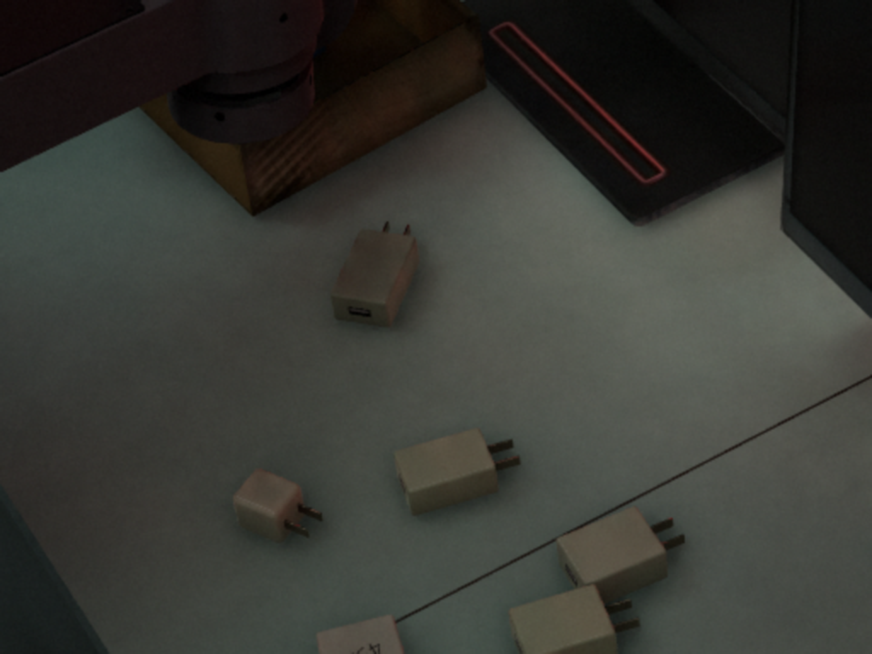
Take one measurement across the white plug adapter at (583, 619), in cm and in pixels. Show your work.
Actual size ≈ 6.4 cm
Edge pixels: (509, 619), (638, 619)
Size in pixels = 638 − 509 = 129 px
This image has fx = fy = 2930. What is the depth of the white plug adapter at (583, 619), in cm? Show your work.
Distance = focal length × actual size ÷ size in pixels = 2930 × 6.4 ÷ 129 = 145.4 cm
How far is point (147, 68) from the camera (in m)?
1.229
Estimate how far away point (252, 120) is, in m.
1.279
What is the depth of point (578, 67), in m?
1.766
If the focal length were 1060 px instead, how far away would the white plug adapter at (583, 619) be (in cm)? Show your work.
Distance = focal length × actual size ÷ size in pixels = 1060 × 6.4 ÷ 129 = 52.6 cm
